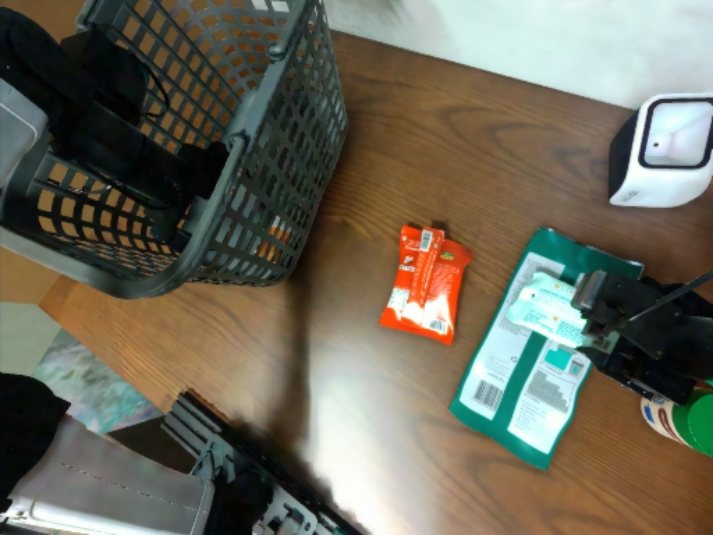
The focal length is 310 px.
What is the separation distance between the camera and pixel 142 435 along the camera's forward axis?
3.253 feet

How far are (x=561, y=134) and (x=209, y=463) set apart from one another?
0.74m

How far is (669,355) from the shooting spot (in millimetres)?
283

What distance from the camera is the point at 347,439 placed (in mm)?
473

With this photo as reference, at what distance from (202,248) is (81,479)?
0.607 feet

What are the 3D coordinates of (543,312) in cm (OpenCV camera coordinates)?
(23.9, 5.8, 39.9)

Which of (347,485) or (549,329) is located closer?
(549,329)

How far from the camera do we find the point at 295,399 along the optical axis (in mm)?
504

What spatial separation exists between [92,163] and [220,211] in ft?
0.44

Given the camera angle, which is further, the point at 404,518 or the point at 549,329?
the point at 404,518

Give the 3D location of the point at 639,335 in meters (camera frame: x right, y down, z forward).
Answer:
(0.256, 0.061, 0.282)

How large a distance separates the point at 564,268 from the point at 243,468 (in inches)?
21.33

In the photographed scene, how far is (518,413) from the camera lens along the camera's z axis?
0.42 meters

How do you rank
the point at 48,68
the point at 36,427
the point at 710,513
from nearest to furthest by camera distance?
1. the point at 36,427
2. the point at 48,68
3. the point at 710,513

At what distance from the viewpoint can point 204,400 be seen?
1.770ft

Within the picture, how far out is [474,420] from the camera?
1.413ft

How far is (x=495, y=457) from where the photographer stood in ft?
1.39
